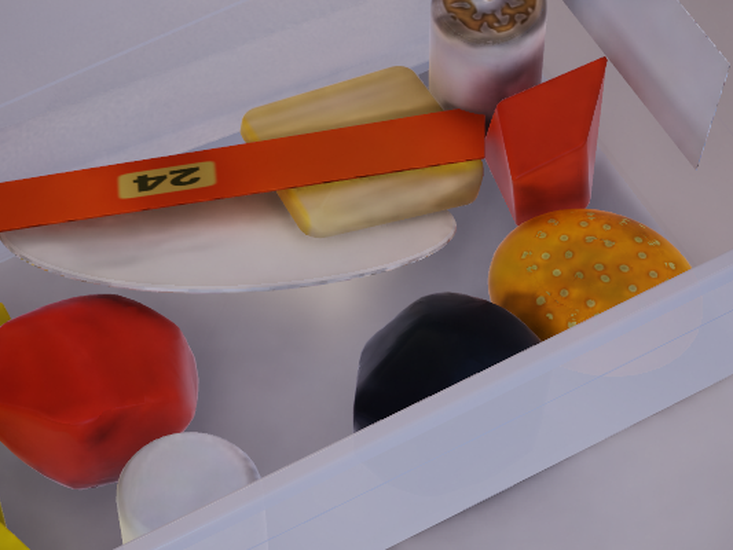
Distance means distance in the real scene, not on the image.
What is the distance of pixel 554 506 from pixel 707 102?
0.437ft

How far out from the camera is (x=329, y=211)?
0.801m

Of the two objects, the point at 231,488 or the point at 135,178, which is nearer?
the point at 231,488

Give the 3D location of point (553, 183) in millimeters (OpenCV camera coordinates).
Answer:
(60, -29, 815)

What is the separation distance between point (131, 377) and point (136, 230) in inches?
2.34

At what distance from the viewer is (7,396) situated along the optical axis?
0.737 metres

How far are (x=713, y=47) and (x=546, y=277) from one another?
89 millimetres

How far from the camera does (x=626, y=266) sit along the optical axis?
0.799 m

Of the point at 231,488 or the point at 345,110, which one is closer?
the point at 231,488

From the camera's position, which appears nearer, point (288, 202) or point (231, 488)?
point (231, 488)

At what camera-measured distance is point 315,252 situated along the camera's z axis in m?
0.796

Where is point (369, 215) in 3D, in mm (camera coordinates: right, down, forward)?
(1, -19, 806)

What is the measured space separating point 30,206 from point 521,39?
166 millimetres

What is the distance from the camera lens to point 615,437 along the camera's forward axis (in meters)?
0.795

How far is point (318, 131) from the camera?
2.720ft

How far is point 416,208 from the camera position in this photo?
0.815m

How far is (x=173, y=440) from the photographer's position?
73.4cm

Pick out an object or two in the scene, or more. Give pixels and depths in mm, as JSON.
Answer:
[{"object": "pale yellow block", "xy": [363, 200], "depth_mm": 806}, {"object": "red toy", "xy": [552, 175], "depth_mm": 810}]
